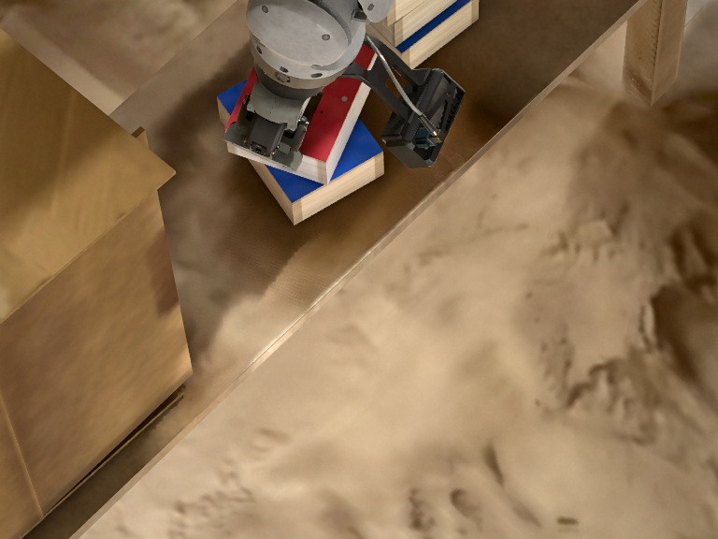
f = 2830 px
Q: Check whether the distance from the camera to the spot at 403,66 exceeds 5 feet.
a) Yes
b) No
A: a)
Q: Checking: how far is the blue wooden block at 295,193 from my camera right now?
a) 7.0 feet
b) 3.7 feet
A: a)
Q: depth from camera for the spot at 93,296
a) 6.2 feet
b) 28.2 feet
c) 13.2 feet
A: a)
